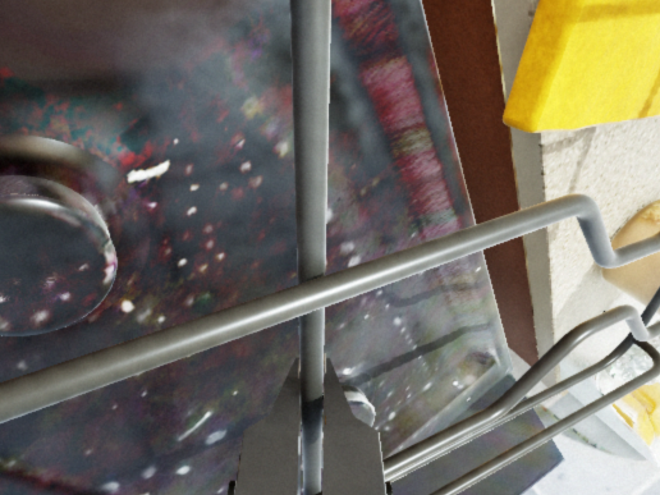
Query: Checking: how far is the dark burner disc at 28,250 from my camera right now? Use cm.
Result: 15.8 centimeters.
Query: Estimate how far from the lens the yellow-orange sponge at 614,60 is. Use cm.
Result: 21.8 centimeters.
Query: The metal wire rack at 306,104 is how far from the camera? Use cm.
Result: 7.1 centimeters.
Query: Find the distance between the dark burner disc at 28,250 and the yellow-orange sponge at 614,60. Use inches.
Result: 10.0 inches.
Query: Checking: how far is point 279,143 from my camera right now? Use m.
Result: 0.213 meters.
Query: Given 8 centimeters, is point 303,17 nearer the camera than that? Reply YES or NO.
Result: YES.
